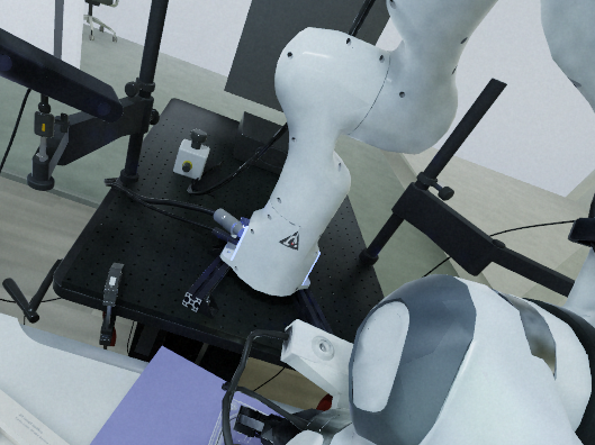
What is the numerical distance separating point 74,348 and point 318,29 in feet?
1.840

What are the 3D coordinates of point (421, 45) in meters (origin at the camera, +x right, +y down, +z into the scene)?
(0.116, -0.182, 0.526)

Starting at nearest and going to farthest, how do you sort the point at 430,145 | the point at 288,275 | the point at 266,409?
the point at 266,409 < the point at 430,145 < the point at 288,275

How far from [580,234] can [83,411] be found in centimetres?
53.7

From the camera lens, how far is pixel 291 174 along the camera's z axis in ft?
2.116

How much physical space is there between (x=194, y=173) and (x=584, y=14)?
872 mm

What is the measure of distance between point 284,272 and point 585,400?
497mm

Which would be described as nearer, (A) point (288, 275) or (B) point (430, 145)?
(B) point (430, 145)

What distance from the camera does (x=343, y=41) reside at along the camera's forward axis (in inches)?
22.58

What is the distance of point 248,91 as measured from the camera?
6.082ft

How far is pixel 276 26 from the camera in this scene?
1.759 m

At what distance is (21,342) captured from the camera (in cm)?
47.3

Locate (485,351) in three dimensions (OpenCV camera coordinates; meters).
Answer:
(0.089, 0.069, 0.219)

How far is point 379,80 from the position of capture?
0.581m

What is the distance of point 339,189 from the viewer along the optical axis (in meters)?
0.646

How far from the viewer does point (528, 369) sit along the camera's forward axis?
8.59 inches

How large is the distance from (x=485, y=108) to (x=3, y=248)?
1.752 metres

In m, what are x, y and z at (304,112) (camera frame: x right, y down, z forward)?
(-0.007, -0.140, 0.589)

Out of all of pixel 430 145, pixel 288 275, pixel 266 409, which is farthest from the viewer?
pixel 288 275

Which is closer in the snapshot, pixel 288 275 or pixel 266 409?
pixel 266 409

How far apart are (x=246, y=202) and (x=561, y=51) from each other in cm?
82.3

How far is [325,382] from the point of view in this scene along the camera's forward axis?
1.072ft
